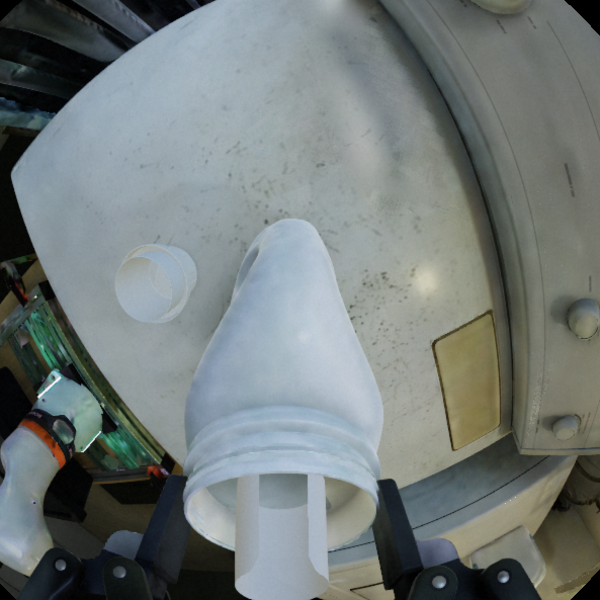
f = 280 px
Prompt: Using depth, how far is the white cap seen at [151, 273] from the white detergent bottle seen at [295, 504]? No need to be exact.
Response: 10 inches.

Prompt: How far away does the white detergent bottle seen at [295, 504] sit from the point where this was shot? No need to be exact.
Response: 4 inches.

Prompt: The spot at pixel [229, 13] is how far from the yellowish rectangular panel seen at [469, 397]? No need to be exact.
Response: 22 inches.

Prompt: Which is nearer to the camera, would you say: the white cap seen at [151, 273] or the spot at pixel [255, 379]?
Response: The spot at pixel [255, 379].

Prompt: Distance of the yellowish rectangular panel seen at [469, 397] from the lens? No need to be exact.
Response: 13 inches.

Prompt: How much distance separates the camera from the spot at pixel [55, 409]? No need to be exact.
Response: 14 inches.

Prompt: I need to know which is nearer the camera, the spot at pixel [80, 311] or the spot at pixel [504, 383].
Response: The spot at pixel [80, 311].

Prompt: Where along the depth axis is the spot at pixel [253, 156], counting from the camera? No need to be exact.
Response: 9 inches.

